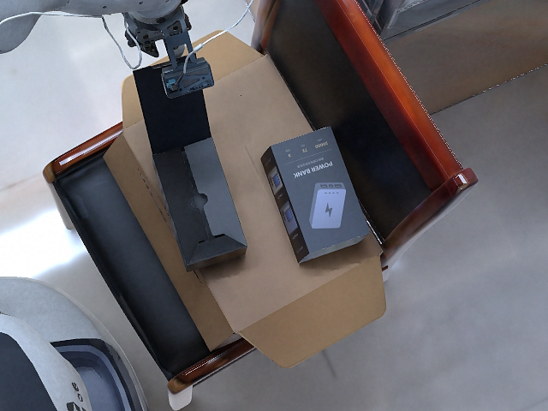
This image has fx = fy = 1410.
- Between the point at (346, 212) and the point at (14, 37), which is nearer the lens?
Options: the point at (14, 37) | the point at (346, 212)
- the point at (14, 37)
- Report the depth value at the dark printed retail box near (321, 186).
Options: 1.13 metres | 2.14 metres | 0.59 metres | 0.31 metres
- 2.14 metres
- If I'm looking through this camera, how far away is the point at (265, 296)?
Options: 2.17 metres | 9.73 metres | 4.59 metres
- 2.17 metres
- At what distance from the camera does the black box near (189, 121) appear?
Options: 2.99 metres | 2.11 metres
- 2.11 metres
